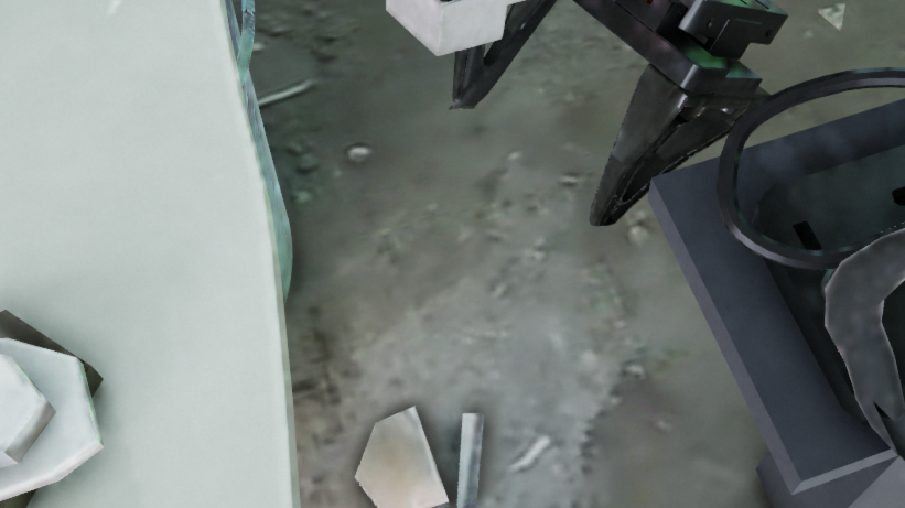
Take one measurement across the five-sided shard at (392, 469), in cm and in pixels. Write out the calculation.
Real size ≈ 4.2 cm
Edge pixels: (357, 482), (432, 456)
Size in the image = √((432 − 357)² + (482 − 456)²) = 79 px
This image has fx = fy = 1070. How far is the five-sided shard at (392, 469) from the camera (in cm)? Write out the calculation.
Distance from the camera = focal length × real size ÷ size in the image = 1070 × 4.2 ÷ 79 = 56.9 cm
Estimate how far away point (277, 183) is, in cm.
60.7
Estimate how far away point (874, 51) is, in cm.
72.6
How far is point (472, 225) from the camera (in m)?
0.664
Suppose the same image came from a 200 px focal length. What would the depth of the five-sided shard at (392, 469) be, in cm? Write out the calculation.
Distance from the camera = focal length × real size ÷ size in the image = 200 × 4.2 ÷ 79 = 10.6 cm
